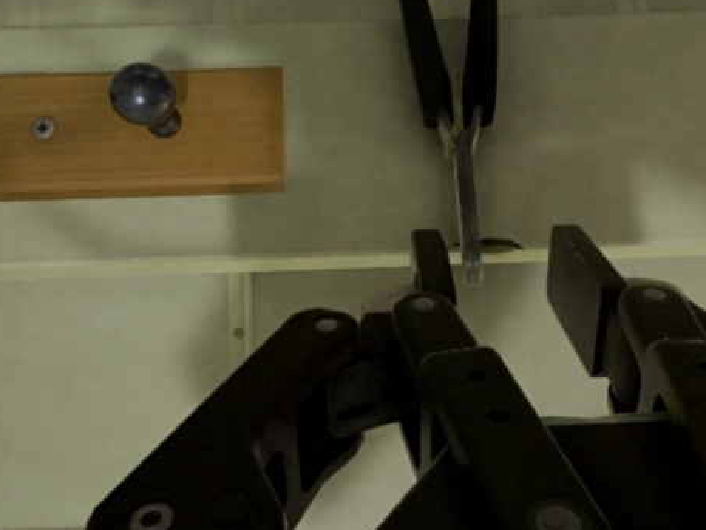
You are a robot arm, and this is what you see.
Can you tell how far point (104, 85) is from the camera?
22.6 centimetres.
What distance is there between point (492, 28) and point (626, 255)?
9.9 centimetres.
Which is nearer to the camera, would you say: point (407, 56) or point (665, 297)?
Point (665, 297).
